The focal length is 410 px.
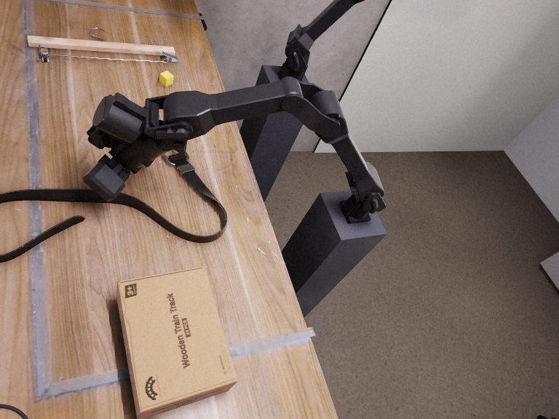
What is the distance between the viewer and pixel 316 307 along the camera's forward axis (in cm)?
183.1

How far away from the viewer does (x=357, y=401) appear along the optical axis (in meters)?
1.642

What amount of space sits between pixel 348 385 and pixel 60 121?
1.421 m

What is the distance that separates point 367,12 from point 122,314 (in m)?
1.626

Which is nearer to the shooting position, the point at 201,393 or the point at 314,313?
the point at 201,393

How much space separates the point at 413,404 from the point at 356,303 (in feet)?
1.550

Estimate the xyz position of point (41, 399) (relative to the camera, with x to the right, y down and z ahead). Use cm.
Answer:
(-34.7, 27.8, 59.5)

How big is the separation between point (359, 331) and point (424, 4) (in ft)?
4.853

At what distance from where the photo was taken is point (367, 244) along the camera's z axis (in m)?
1.041

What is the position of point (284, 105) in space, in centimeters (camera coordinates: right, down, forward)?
(0.8, -17.0, 66.2)

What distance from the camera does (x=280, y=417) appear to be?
2.252 feet

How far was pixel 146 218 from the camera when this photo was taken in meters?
0.823

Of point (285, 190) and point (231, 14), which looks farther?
point (285, 190)

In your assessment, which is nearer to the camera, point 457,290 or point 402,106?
point 457,290

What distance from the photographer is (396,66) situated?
2054 mm

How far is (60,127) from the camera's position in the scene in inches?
34.76

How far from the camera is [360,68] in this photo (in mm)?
1987
